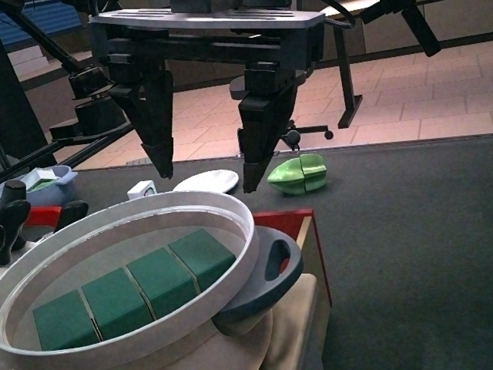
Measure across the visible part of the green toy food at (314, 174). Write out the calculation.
Actual span ~ 4.4 cm
Edge pixels: (311, 154), (317, 188)
Span in the image = sqrt((317 - 311)**2 + (188 - 154)**2) = 35 px
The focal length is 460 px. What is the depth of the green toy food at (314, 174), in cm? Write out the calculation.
Depth = focal length * actual span / span in the image = 460 * 4.4 / 35 = 57.8 cm
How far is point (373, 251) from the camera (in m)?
0.441
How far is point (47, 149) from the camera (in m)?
1.102
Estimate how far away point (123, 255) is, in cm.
25.7
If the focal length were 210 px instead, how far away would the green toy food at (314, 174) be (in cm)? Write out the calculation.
Depth = focal length * actual span / span in the image = 210 * 4.4 / 35 = 26.4 cm
